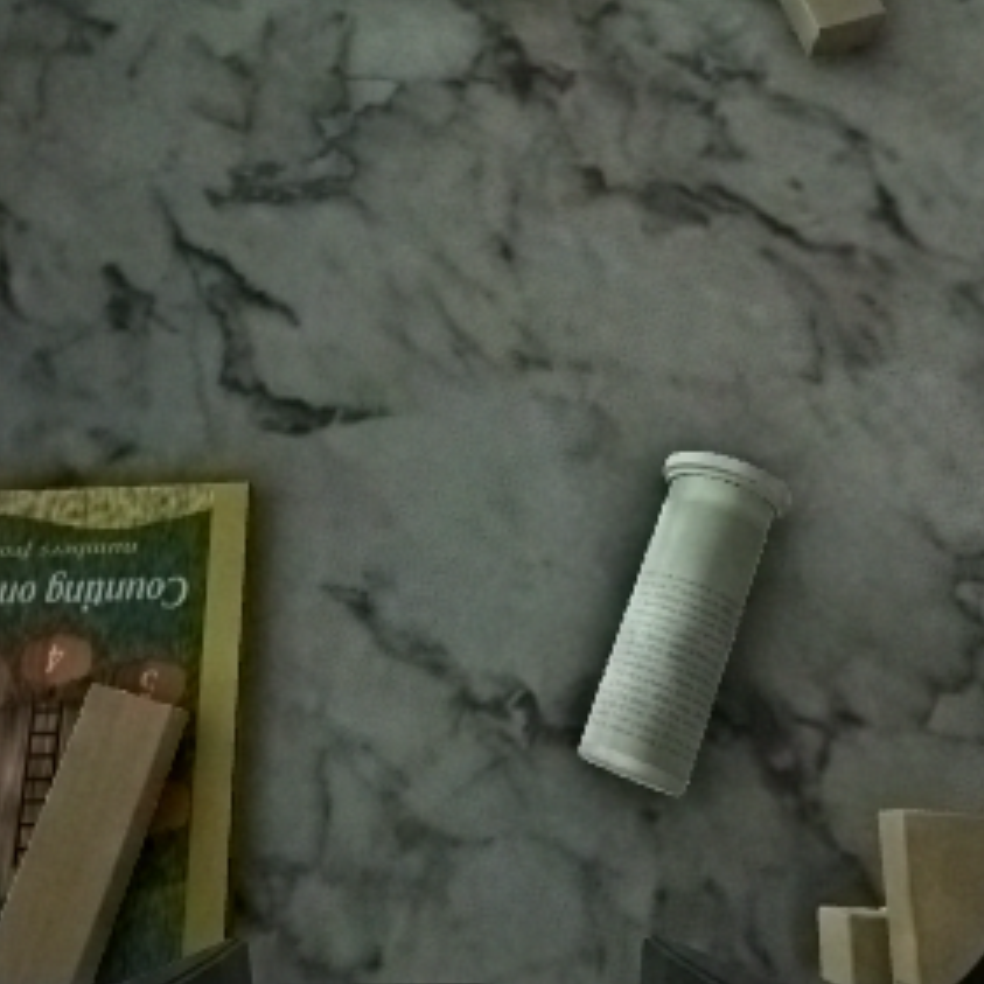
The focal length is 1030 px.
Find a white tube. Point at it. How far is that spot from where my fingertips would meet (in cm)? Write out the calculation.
Where the fingertips would meet: pixel (445, 962), depth ≈ 15.0 cm
White tube: pixel (649, 723), depth ≈ 25.7 cm
Forward = object depth − fingertip depth = 25.7 − 15.0 = 10.7 cm
Right of the fingertips ≈ 5.0 cm
Down from the fingertips ≈ -0.5 cm
Straight-line distance = √(forward² + right² + down²) = √(10.7² + 5.0² + (-0.5)²) = 11.8 cm
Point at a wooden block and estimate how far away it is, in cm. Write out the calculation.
Position in the image: (78, 863)
Edges: (35, 831), (132, 866)
Apparent size = √((132 − 35)² + (866 − 831)²) = 103 px
Real size ≈ 2.6 cm
Distance from the camera = focal length × real size / apparent size = 1030 × 2.6 / 103 = 26.0 cm
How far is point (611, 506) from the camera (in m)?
0.308
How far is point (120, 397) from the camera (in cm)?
33.6
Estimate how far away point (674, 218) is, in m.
0.341
